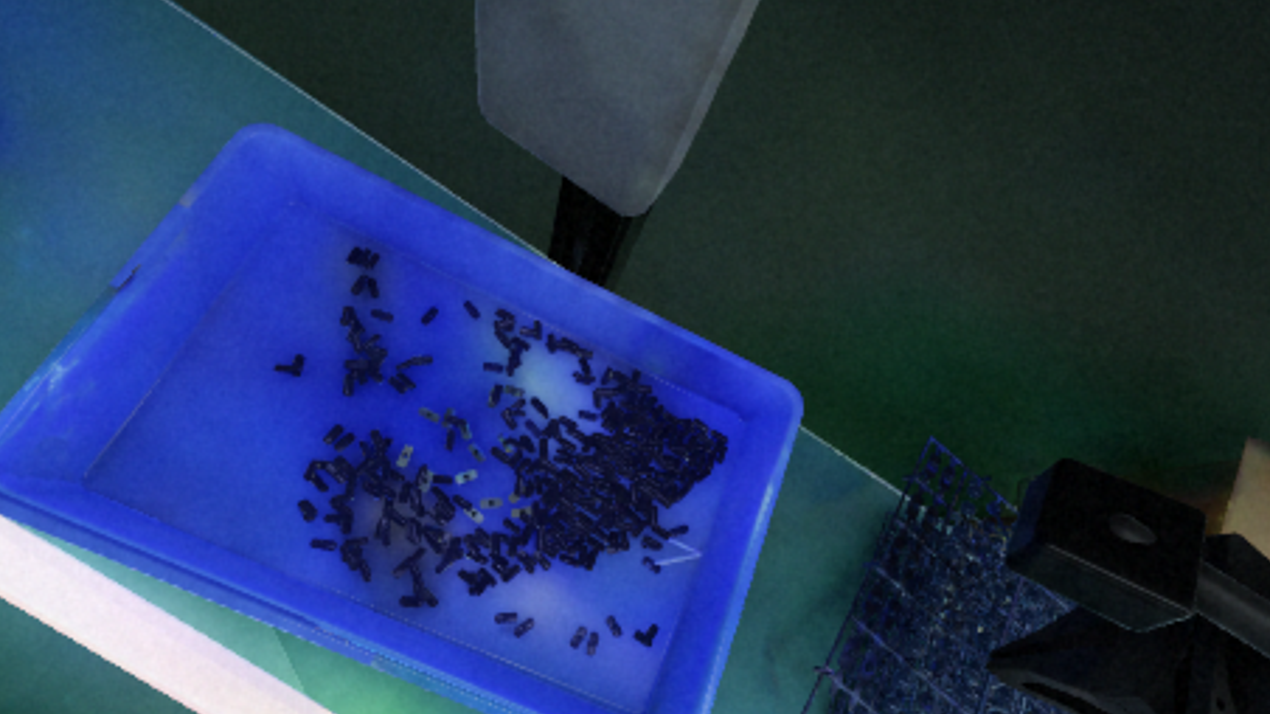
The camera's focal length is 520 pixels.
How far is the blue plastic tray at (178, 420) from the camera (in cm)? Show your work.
True span ≈ 46.9 cm
Edge pixels: (92, 301), (752, 571)
Span in the image = √((752 − 92)² + (571 − 301)²) = 713 px
Depth = focal length × true span ÷ span in the image = 520 × 46.9 ÷ 713 = 34.2 cm
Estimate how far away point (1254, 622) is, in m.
0.156
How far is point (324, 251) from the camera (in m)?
0.413
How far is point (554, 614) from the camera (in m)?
0.385
